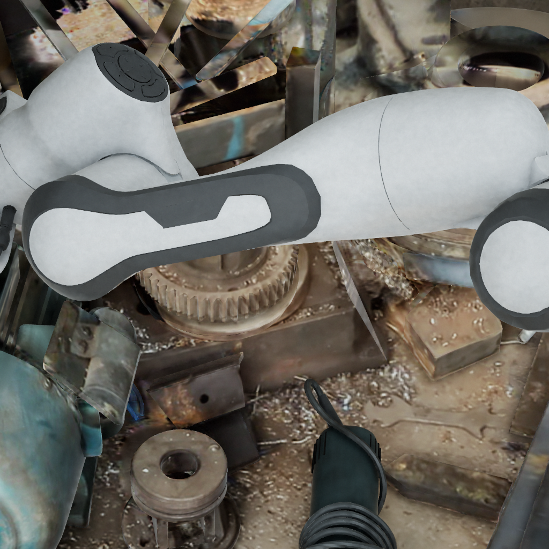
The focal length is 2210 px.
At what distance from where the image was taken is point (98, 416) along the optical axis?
1.997 m

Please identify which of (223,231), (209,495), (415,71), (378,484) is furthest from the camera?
(415,71)

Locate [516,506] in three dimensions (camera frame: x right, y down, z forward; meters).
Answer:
(0.219, 0.211, 2.009)

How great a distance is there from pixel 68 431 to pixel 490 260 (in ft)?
1.743

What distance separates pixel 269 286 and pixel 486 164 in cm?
51.0

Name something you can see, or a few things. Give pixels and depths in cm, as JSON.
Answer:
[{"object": "round metal collar", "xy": [198, 499], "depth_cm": 199.7}, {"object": "dark green angle grinder", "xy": [357, 510], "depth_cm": 202.2}, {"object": "brown pointed block", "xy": [413, 478], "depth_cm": 212.5}, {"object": "rusty steel angle plate", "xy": [210, 387], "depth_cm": 213.6}]

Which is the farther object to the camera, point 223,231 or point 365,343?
point 365,343

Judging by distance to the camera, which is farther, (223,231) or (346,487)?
(346,487)

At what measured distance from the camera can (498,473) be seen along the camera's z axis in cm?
215.3

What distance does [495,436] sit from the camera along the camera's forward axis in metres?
2.187

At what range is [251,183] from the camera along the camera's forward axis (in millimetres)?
1683

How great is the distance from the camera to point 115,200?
1726 millimetres

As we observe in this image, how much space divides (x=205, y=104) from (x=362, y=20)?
0.213 m

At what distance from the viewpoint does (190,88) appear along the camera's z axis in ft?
7.291

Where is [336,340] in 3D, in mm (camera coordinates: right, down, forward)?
(62, 67, 2222)

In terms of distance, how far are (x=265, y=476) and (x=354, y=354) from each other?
0.561ft

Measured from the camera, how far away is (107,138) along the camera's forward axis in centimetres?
181.0

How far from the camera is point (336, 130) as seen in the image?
1693 millimetres
